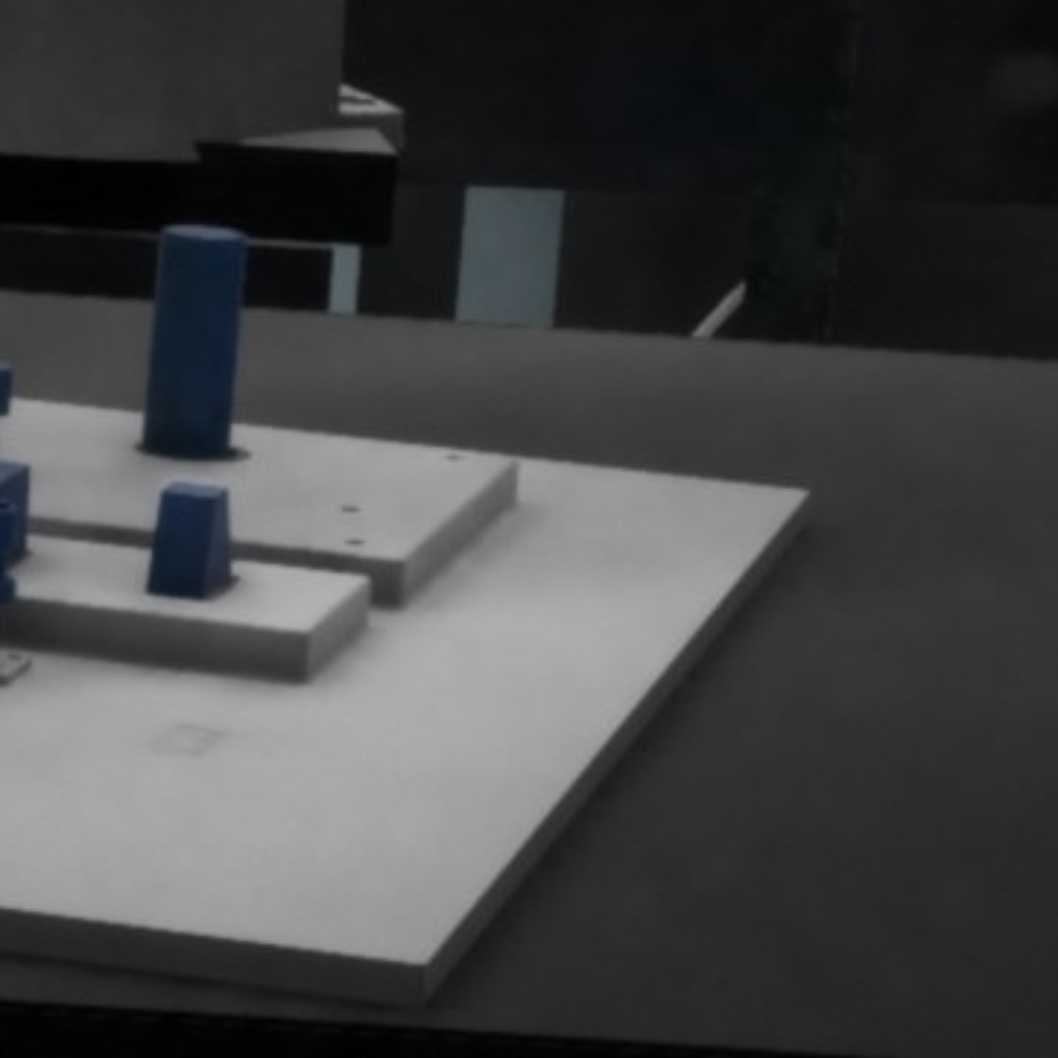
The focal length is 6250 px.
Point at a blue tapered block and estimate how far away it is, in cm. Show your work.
Pixel: (197, 547)
Opposite edges: (186, 598), (200, 485)
Span in pixels = sqrt((200 - 186)**2 + (598 - 485)**2) = 114 px
Actual span ~ 2.0 cm
Depth = focal length * actual span / span in pixels = 6250 * 2.0 / 114 = 109.6 cm
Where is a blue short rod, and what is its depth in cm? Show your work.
Pixel: (182, 317)
Opposite edges: (184, 458), (205, 228)
Span in pixels = sqrt((205 - 184)**2 + (458 - 228)**2) = 231 px
Actual span ~ 4.2 cm
Depth = focal length * actual span / span in pixels = 6250 * 4.2 / 231 = 113.6 cm
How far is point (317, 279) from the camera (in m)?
1.530
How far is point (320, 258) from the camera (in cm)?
152.9
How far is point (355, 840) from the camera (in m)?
0.901
